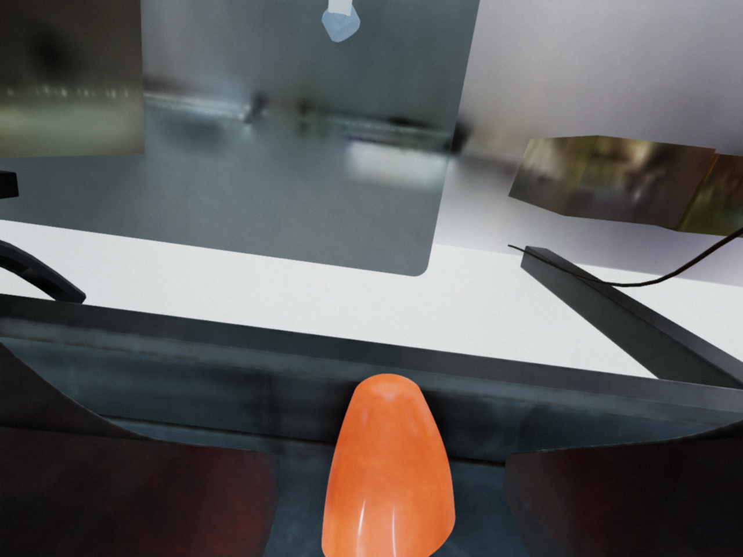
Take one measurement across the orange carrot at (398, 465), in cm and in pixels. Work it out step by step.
True size ~ 2.7 cm
Endpoints: (331, 465), (449, 465)
Size in pixels = 449 - 331 = 118 px
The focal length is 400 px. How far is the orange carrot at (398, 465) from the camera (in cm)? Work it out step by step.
Distance = focal length * true size / size in pixels = 400 * 2.7 / 118 = 9.2 cm
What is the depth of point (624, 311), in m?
0.530
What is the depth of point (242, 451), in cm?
7.8
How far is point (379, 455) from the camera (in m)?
0.087
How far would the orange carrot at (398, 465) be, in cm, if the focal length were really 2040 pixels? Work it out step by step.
Distance = focal length * true size / size in pixels = 2040 * 2.7 / 118 = 46.7 cm
